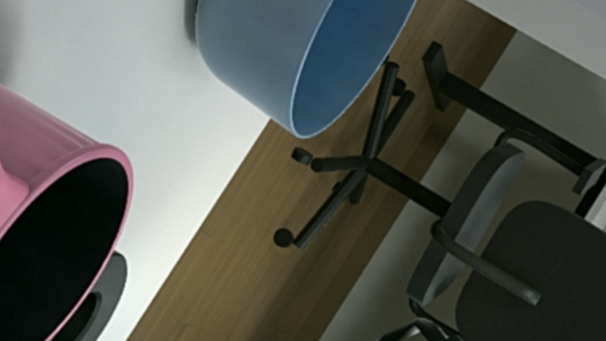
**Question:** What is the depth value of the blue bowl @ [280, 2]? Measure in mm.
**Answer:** 499 millimetres.

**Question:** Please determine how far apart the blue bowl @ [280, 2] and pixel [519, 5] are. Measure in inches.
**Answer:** 20.2 inches or so.

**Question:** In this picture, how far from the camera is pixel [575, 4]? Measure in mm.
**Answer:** Depth: 903 millimetres.

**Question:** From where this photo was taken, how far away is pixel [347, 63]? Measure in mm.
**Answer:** That's 597 millimetres.

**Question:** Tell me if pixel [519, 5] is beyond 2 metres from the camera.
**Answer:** No.

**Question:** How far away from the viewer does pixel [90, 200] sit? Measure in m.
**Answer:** Its depth is about 0.439 metres.

